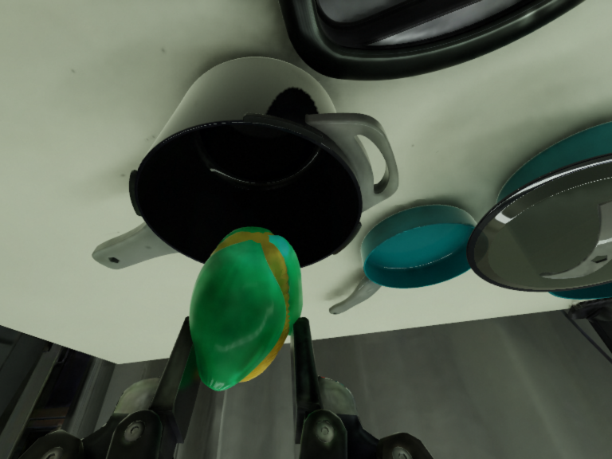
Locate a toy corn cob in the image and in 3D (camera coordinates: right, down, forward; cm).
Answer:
(243,268), at (-2.0, 1.2, 8.2)

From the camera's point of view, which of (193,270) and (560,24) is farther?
(193,270)

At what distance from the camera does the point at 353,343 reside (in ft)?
2.252

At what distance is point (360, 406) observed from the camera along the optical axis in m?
0.609

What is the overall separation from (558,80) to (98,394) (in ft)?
5.033

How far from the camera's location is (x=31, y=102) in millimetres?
159

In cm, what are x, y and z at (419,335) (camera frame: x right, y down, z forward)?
(25.6, 24.7, 67.4)

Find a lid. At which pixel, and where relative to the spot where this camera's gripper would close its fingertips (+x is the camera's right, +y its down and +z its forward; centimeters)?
[526, 234], offset (15.1, -4.1, 5.8)

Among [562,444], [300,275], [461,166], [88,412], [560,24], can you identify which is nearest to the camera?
[300,275]

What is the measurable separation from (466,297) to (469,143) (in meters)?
0.284

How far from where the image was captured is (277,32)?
14.9 cm

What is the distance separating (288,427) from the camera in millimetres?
634

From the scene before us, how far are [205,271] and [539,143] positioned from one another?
0.258 m

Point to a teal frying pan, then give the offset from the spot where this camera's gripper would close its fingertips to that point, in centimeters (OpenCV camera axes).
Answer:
(398, 243), offset (12.1, -2.9, 19.0)

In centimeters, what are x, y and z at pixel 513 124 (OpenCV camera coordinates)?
(14.2, -7.4, 21.1)

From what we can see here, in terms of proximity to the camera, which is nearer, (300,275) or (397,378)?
(300,275)

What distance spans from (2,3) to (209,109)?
13.8cm

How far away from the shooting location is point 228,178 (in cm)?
21.9

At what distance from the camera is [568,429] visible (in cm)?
52.7

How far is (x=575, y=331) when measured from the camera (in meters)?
0.634
